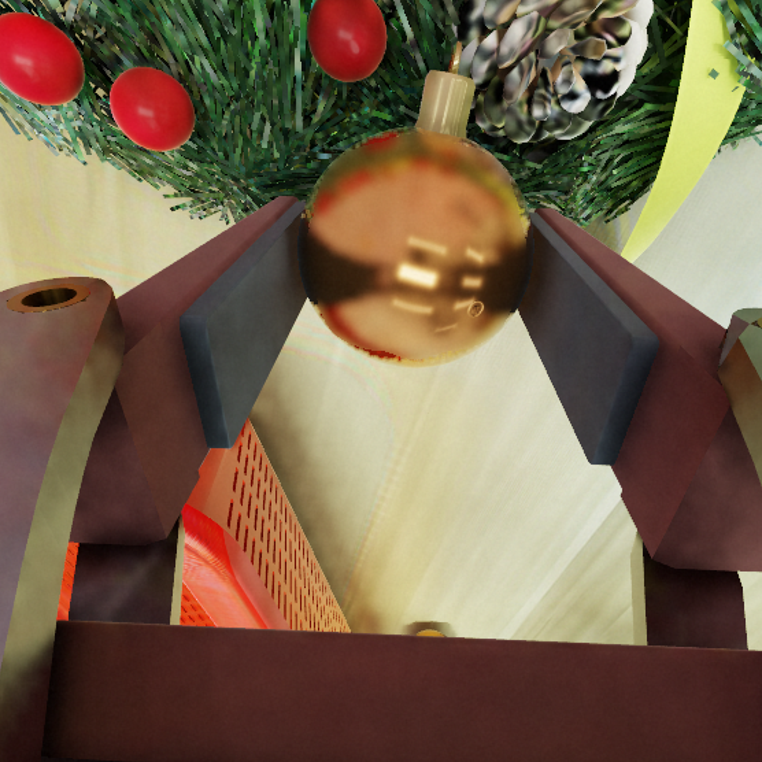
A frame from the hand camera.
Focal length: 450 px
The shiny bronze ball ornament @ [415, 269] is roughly 4.3 cm across.
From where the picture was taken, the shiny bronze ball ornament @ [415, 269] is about 7.3 cm away.
